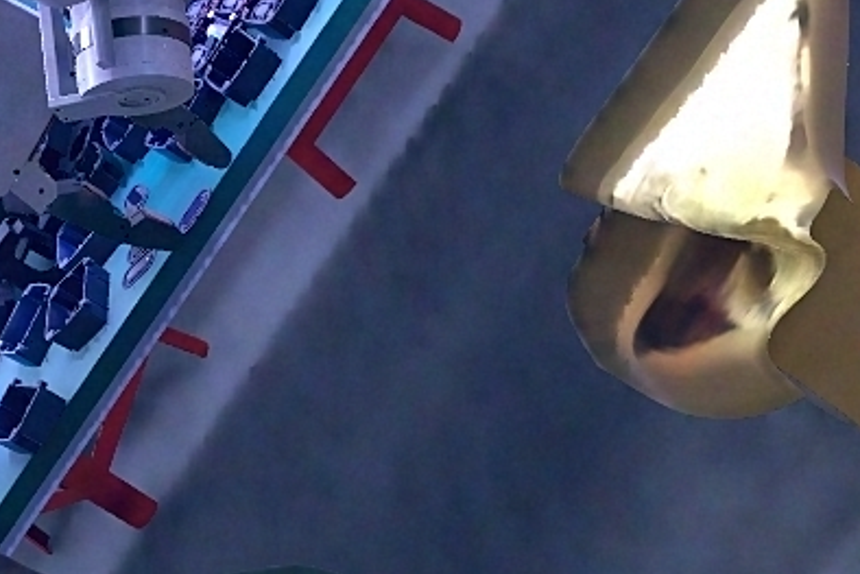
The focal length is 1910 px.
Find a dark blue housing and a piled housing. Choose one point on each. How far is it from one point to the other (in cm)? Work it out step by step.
Dark blue housing: at (38, 404), depth ≈ 173.5 cm
Piled housing: at (12, 269), depth ≈ 189.0 cm
Offset in the image plane ≈ 13.6 cm
Depth offset = 189.0 - 173.5 = 15.5 cm
Straight-line distance = √(offset in the image plane² + depth offset²) = √(13.6² + 15.5²) = 20.6 cm
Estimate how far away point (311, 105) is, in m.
1.822
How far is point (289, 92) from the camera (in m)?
1.733
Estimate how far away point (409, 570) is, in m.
2.537
